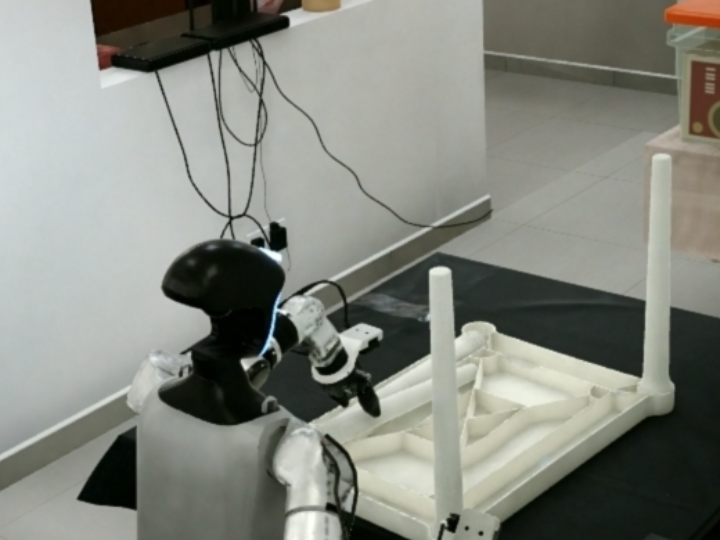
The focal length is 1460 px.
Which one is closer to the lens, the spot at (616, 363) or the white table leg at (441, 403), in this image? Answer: the white table leg at (441, 403)
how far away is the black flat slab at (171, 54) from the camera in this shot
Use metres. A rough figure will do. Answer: ~3.9 m
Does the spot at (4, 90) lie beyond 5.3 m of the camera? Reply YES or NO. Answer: NO
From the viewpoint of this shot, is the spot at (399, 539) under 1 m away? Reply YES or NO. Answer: NO
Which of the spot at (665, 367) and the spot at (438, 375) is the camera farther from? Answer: the spot at (665, 367)
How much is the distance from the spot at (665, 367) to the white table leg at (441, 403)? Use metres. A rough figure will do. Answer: ~0.6 m
